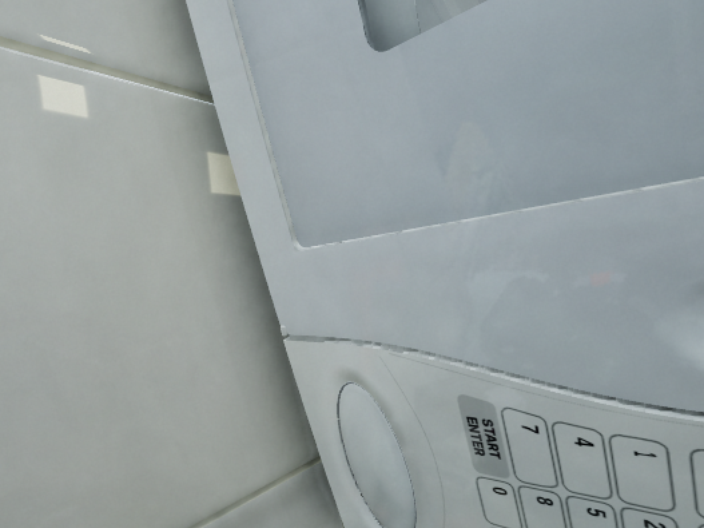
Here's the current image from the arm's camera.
[request] How far is the point at [579, 523] from where the picture was taken in millimetres? Number only.
[reply] 118
[request] So is the point at [66, 54] further from the camera than 210 millimetres, would you say?
[reply] No.
[request] For the point at [279, 294] and the point at [640, 237], which is farther from the camera?
[reply] point at [279, 294]
[request] What's the depth to the point at [428, 169] in millimetres? Number only.
[reply] 116
[request] Tell me the distance from the camera to the point at [262, 95]. Use millimetres. Number only.
[reply] 141
